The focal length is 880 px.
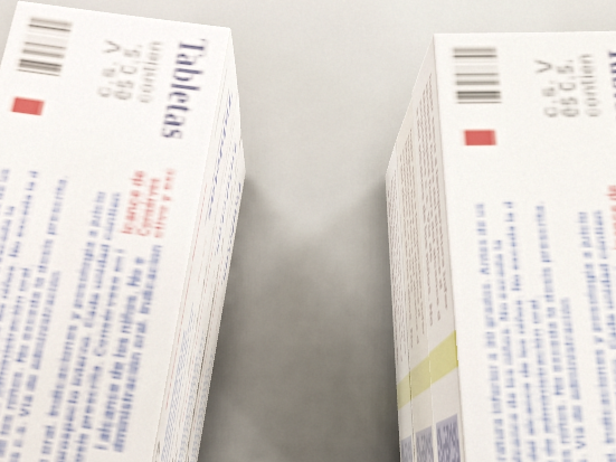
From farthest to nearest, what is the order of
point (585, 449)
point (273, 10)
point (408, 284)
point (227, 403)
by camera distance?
point (273, 10) > point (227, 403) > point (408, 284) > point (585, 449)

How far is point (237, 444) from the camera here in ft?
0.729

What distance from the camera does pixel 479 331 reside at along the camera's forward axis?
0.154 meters

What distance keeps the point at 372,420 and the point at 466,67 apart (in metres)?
0.099

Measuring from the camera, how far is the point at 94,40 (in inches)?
6.60

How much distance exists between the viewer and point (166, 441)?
0.158 m

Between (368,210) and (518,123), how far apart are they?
0.081 meters

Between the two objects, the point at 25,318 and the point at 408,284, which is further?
the point at 408,284

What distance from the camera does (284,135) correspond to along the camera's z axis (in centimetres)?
24.8

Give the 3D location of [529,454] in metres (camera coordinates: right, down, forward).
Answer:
(0.037, 0.037, 0.148)

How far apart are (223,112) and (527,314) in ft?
0.230

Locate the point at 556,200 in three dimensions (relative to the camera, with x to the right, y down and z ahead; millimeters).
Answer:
(45, -5, 161)

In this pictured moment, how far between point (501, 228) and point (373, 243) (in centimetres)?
8.2

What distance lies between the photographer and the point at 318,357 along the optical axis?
0.230m

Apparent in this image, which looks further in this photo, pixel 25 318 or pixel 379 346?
pixel 379 346

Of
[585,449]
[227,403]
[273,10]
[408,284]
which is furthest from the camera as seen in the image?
[273,10]

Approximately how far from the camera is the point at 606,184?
0.534ft

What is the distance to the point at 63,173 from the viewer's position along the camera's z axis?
160mm

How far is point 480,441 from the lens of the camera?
148 mm

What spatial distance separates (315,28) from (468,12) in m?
0.046

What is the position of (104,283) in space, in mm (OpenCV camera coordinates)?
(-36, 9, 154)
